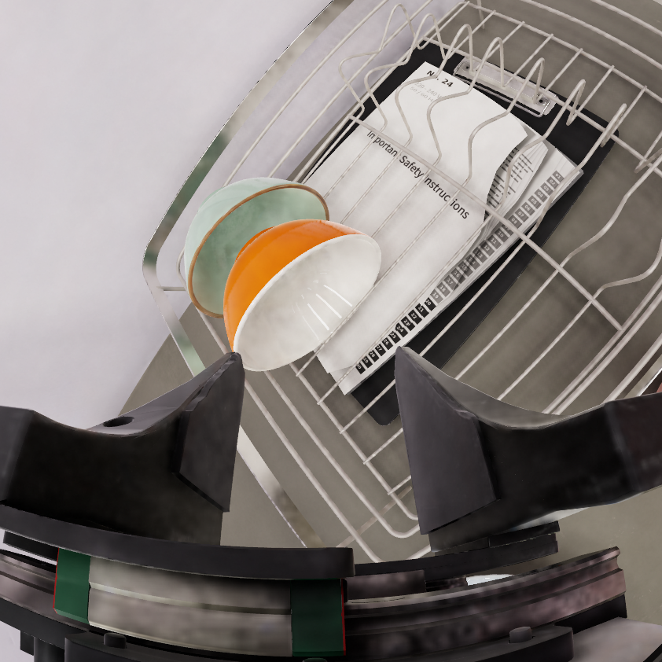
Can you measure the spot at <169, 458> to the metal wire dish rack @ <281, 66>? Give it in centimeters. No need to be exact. About 28 centimeters.
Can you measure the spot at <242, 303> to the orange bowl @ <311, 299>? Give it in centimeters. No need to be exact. About 10 centimeters.
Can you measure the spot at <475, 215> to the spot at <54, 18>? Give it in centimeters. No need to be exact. About 32 centimeters.
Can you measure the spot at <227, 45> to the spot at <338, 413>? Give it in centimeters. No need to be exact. About 31 centimeters.
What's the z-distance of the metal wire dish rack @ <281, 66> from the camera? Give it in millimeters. The metal wire dish rack @ <281, 66> sits about 240 millimeters away.
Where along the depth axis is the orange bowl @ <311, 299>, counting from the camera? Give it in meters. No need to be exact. Depth: 0.30 meters.
